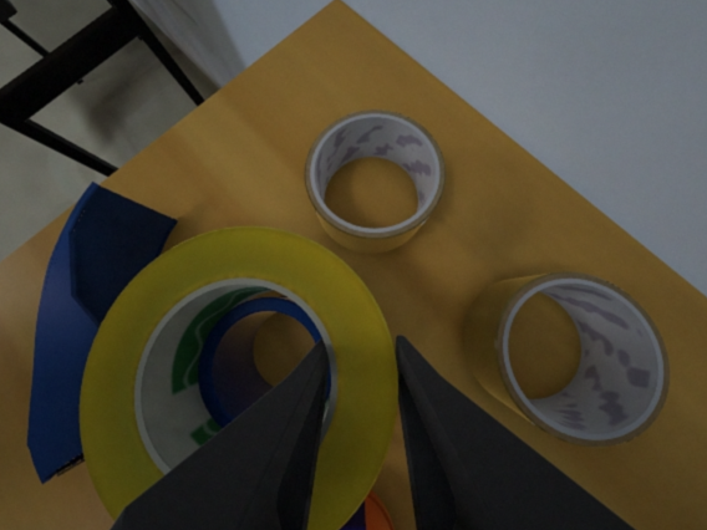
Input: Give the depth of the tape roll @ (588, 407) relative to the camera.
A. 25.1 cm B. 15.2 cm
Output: B
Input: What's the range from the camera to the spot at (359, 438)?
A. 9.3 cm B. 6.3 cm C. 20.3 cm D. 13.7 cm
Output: A
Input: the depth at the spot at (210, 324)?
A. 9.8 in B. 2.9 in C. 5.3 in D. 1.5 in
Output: C
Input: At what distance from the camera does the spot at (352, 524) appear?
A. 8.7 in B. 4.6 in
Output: B
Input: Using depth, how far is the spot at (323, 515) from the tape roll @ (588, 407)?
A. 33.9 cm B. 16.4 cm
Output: B
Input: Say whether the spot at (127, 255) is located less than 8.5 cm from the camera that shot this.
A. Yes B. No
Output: B
